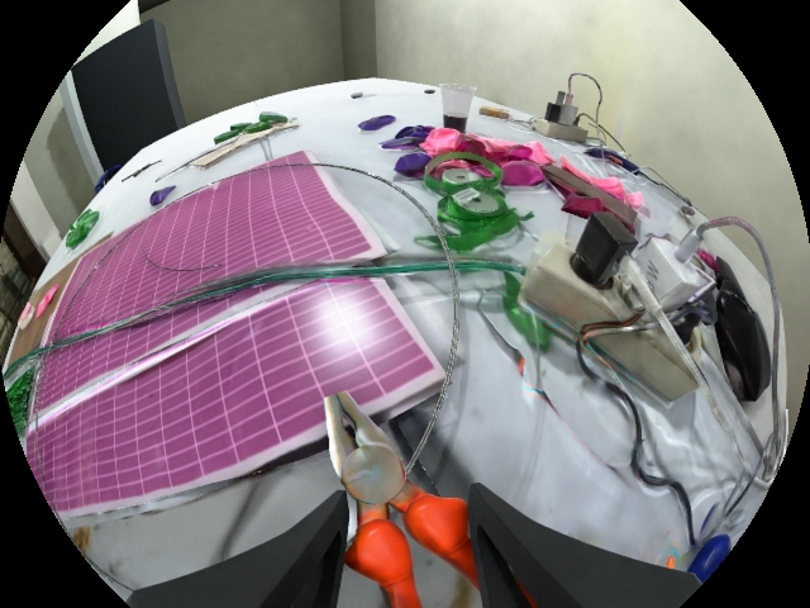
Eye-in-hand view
* **L/R of pixel (676, 270) w.r.t. gripper:** right
* **lens-to-pixel (241, 210) distance:** 11.1 inches
* **fingers to pixel (432, 356) forward along the approach axis:** 3.1 inches
* **the pink grid sheet at (119, 438) vertical misalignment, end effector frame:** down: 1.5 inches
